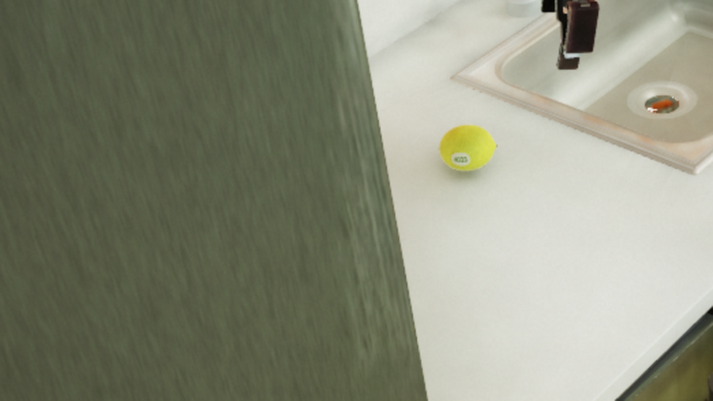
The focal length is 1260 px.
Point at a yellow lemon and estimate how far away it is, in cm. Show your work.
Pixel: (479, 149)
Opposite edges: (448, 165), (484, 129)
Size in the image = sqrt((484 - 448)^2 + (165 - 129)^2) = 51 px
Real size: about 5.7 cm
Depth = focal length * real size / size in the image = 1260 * 5.7 / 51 = 140.8 cm
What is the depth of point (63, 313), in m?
0.65
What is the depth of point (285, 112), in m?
0.71
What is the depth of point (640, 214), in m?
1.32
